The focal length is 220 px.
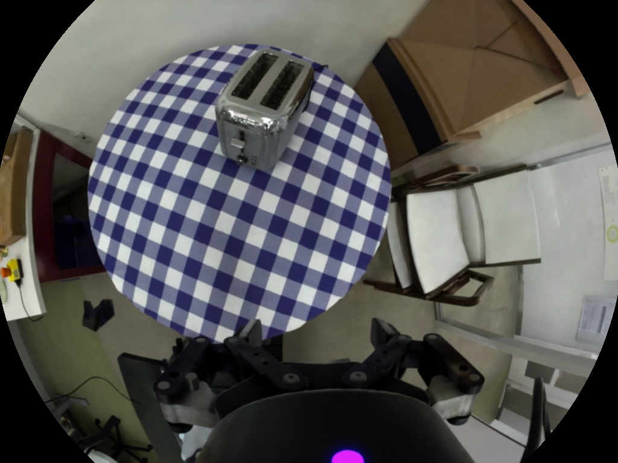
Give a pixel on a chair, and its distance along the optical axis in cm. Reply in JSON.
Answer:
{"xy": [438, 232], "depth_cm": 86.4}

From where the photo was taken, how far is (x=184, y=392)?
0.062 metres

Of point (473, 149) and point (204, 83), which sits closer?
point (204, 83)

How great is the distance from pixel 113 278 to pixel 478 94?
1272 millimetres

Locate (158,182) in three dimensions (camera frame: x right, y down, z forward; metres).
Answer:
(-0.380, -0.123, 0.448)

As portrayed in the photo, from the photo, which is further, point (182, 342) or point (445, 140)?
point (445, 140)

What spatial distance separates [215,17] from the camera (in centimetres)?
41.2

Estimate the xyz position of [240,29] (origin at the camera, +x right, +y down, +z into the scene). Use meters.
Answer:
(-0.244, -0.719, 0.509)

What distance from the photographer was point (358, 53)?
30.42 inches

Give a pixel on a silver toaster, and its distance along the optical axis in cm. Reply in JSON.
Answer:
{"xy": [276, 81], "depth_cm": 36.1}

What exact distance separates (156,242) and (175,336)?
999 millimetres

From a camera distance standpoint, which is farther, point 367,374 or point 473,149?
point 473,149

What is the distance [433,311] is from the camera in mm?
1498

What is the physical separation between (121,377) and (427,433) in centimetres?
197.3

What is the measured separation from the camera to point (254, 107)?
326 mm

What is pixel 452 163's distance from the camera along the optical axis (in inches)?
41.43

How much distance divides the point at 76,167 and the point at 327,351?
2035mm

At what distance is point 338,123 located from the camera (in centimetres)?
56.8

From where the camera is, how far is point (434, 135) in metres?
0.715
